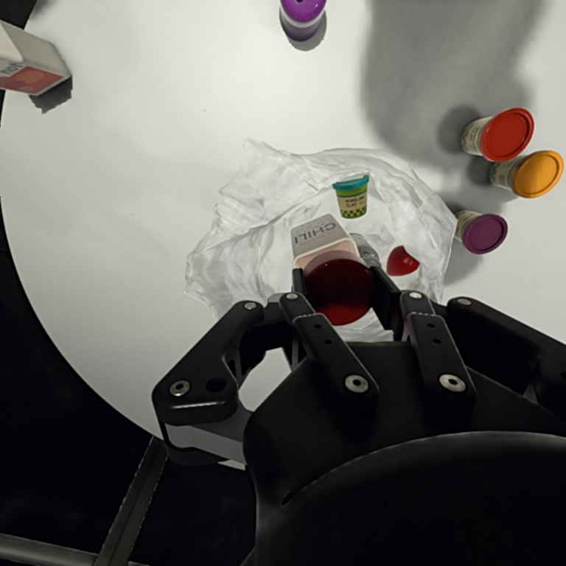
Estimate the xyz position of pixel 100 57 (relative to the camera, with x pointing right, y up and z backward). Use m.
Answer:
(-0.205, 0.254, -0.310)

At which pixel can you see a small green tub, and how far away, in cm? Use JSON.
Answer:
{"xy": [355, 205], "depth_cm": 34.2}

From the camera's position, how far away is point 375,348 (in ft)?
0.312

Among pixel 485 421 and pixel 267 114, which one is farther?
pixel 267 114

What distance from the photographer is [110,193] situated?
0.378 m

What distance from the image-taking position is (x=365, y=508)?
0.036 metres

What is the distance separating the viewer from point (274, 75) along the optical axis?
1.037 ft

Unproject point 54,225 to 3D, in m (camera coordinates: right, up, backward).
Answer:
(-0.330, 0.083, -0.399)

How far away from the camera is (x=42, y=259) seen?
1.391 ft

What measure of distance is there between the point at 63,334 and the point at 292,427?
0.577 m

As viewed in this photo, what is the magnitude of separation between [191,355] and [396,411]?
6.3 cm

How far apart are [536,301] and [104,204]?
2.218 ft

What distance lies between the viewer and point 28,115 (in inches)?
13.27

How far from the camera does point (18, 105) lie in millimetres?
333

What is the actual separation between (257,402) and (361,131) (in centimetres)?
50.7

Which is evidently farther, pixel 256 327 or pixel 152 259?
pixel 152 259

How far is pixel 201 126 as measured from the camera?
340 millimetres

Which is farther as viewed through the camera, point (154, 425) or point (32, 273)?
point (154, 425)
